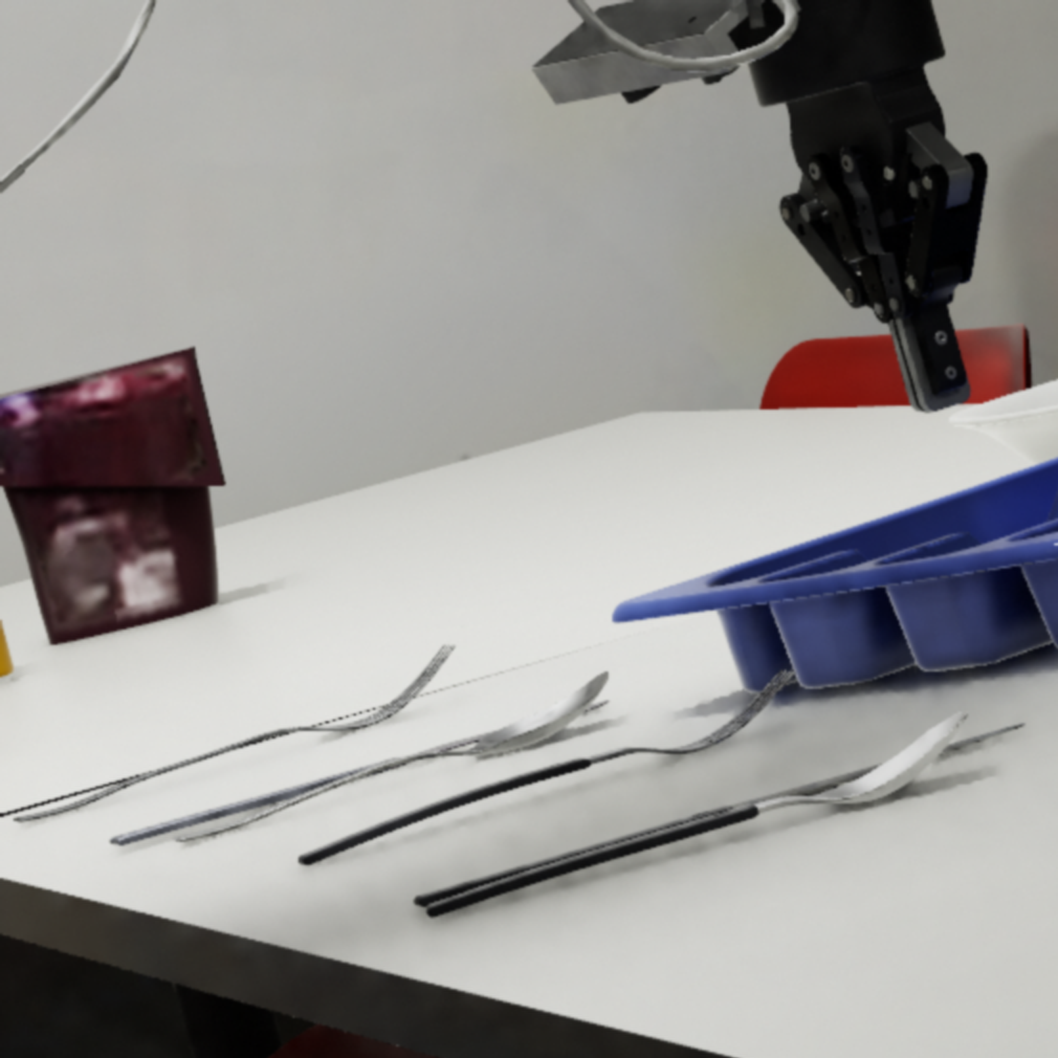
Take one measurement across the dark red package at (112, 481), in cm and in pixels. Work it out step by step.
Actual size: about 13.6 cm
Endpoints: (87, 373), (146, 623)
Apparent size = sqrt((146 - 87)^2 + (623 - 373)^2) = 257 px
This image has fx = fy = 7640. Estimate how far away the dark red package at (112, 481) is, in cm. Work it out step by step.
Distance = focal length * actual size / apparent size = 7640 * 13.6 / 257 = 404.3 cm
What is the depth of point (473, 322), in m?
4.818
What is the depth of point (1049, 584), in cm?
276.4
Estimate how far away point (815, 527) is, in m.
3.604
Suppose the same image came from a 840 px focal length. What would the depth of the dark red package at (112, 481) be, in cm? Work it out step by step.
Distance = focal length * actual size / apparent size = 840 * 13.6 / 257 = 44.5 cm
